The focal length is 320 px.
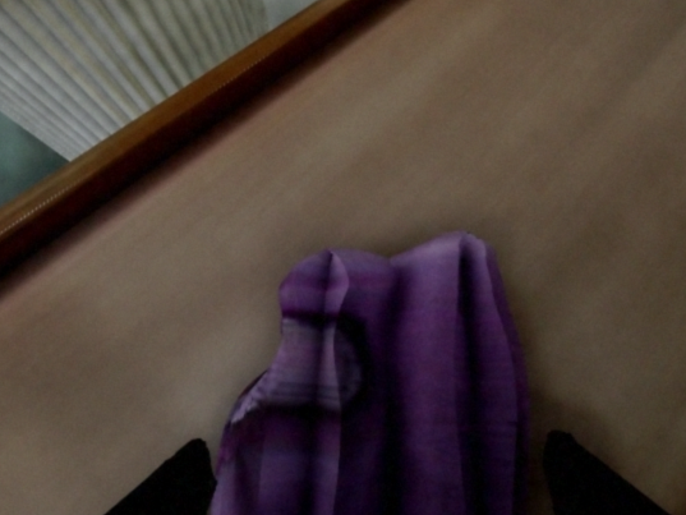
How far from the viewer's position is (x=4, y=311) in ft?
0.495

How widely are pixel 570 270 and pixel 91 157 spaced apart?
224mm

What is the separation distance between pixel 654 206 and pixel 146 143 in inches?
9.82

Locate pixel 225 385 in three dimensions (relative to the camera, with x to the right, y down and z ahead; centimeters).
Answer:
(-4.6, 5.2, 13.8)

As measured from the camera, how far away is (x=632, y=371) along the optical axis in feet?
0.421

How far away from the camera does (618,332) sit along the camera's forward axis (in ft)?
0.436

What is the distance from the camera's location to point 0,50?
0.231 m

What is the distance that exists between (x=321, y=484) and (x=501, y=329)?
0.068 metres

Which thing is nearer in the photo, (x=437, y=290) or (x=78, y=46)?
(x=437, y=290)

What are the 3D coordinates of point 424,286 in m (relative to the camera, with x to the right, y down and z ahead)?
(0.028, 0.009, 0.104)

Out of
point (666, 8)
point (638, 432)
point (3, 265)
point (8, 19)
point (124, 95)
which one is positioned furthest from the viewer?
point (124, 95)

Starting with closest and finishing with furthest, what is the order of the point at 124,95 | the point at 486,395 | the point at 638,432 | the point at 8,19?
the point at 486,395
the point at 638,432
the point at 8,19
the point at 124,95

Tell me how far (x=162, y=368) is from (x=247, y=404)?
5.6 cm

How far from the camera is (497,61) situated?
7.08 inches

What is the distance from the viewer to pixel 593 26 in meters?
0.185

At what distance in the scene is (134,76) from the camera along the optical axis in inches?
10.35

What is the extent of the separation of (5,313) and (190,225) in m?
0.081

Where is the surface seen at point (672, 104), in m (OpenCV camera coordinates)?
(0.189, -0.087, 0.165)

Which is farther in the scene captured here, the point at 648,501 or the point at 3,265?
the point at 3,265

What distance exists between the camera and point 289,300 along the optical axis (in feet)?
0.345

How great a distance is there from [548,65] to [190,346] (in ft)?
0.791

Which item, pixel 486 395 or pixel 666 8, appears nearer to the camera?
pixel 486 395

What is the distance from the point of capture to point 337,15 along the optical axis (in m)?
0.181
